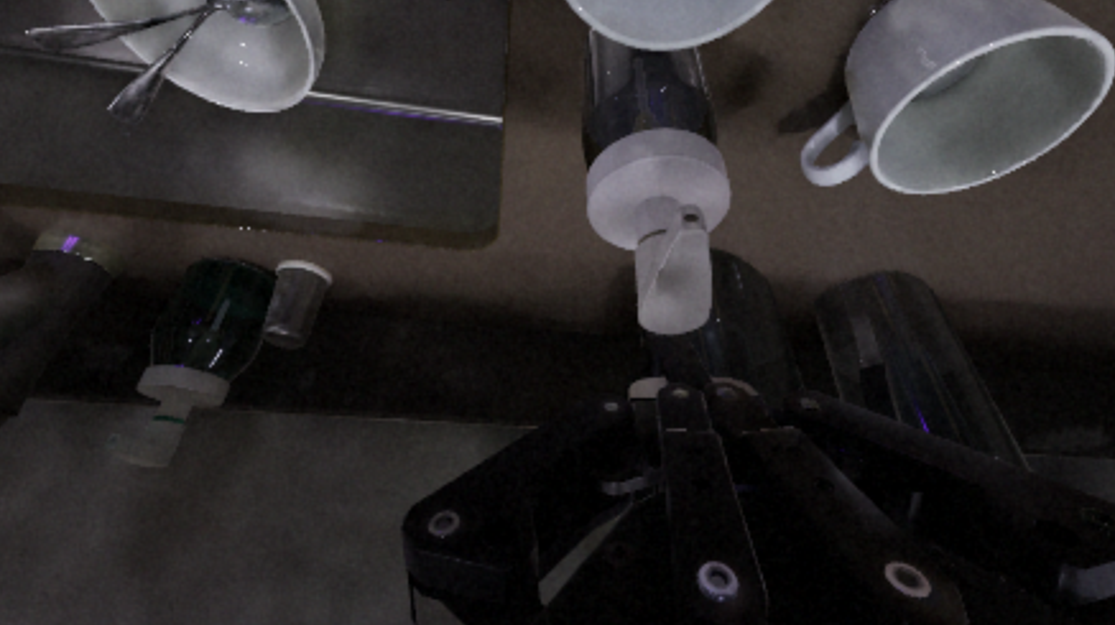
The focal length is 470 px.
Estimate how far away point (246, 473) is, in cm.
42.4
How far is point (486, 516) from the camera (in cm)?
8.1
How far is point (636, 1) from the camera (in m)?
0.194
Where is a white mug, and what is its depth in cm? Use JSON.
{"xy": [940, 57], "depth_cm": 19.3}
